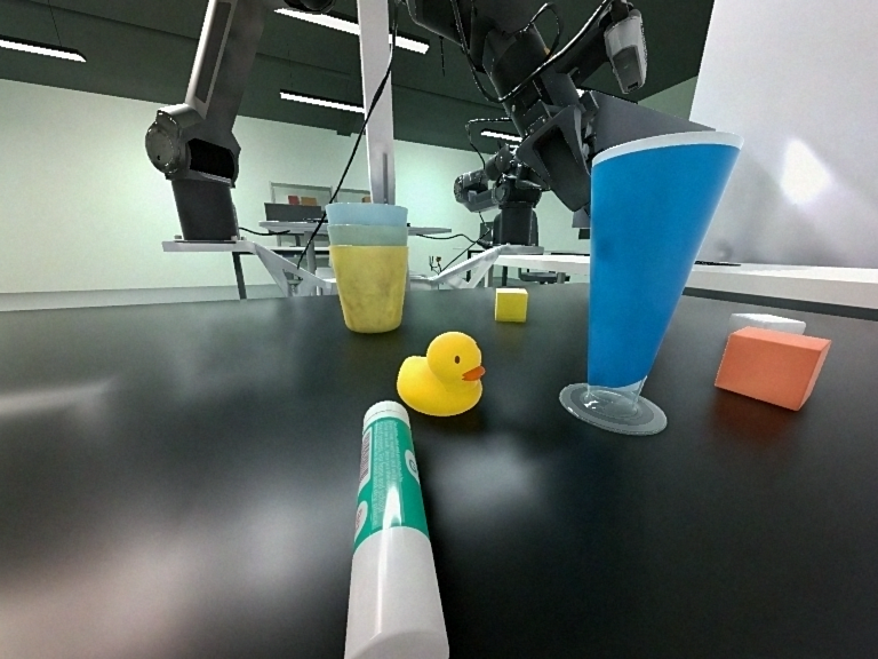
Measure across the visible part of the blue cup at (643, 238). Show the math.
Actual size ~ 12.7 cm
Opposite edges: (593, 425), (672, 133)
Size in the image = sqrt((672 - 593)**2 + (425 - 133)**2) = 302 px
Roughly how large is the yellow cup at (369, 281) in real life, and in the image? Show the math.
Actual size ~ 8.1 cm
Opposite edges: (369, 246), (369, 332)
Size in the image = 332 - 246 = 86 px
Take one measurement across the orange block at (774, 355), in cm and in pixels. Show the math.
Actual size ~ 4.5 cm
Opposite edges: (761, 400), (782, 331)
Size in the image = sqrt((782 - 761)**2 + (400 - 331)**2) = 72 px
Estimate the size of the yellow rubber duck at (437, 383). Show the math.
Actual size ~ 4.3 cm
Opposite edges: (409, 404), (480, 353)
Size in the image = sqrt((480 - 409)**2 + (404 - 353)**2) = 87 px
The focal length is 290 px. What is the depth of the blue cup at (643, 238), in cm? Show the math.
Distance from the camera = focal length * actual size / size in the image = 290 * 12.7 / 302 = 12.2 cm
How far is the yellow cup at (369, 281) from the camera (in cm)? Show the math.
Distance from the camera = focal length * actual size / size in the image = 290 * 8.1 / 86 = 27.3 cm
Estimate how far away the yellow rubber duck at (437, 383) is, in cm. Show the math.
Distance from the camera = focal length * actual size / size in the image = 290 * 4.3 / 87 = 14.3 cm
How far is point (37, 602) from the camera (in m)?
0.070
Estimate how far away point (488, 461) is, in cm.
11.8
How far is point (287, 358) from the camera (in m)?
0.222
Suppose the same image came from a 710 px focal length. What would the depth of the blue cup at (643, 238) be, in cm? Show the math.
Distance from the camera = focal length * actual size / size in the image = 710 * 12.7 / 302 = 29.9 cm
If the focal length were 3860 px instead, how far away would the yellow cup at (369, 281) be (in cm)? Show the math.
Distance from the camera = focal length * actual size / size in the image = 3860 * 8.1 / 86 = 363.6 cm
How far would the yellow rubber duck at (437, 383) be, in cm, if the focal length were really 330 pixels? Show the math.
Distance from the camera = focal length * actual size / size in the image = 330 * 4.3 / 87 = 16.3 cm
